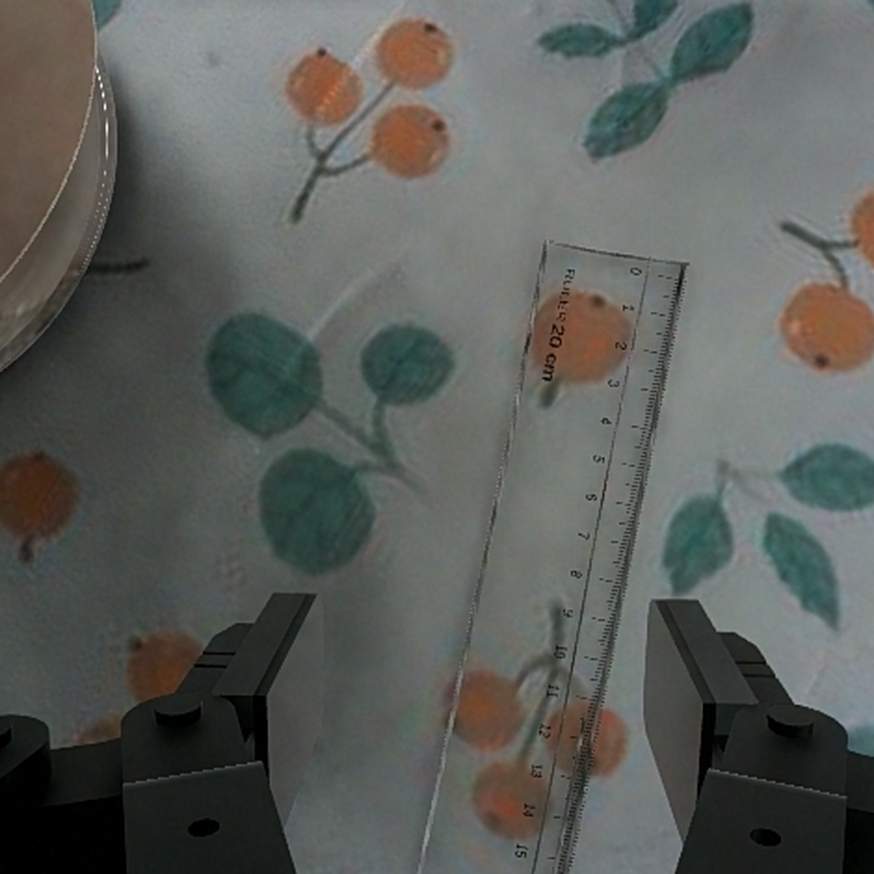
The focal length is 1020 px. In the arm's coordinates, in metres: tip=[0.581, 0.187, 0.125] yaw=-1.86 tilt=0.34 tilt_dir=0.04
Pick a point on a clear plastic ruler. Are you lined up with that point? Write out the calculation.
Clear plastic ruler: pixel (516, 692)
Where the gripper would land: (530, 618)
Gap right in the picture ≈ -0.004 m
Gap up in the picture ≈ -0.019 m
Picture right, in the arm's axes = (cos(yaw), sin(yaw)) = (cos(-1.86), sin(-1.86)) = (-0.285, -0.958)
Picture up, in the arm's axes = (-sin(yaw), cos(yaw)) = (0.958, -0.285)
Move = gap right · picture right + gap up · picture up = -0.004 · (-0.285, -0.958) + (-0.019) · (0.958, -0.285) = (-0.017, 0.009) m
Goal = tip + move = (0.581, 0.187) + (-0.017, 0.009) = (0.564, 0.196) m
Distance to move = √((-0.017)² + 0.009²) = 0.019 m
Lined up (within 0.02 m)? 0.019 < 0.02, so yes
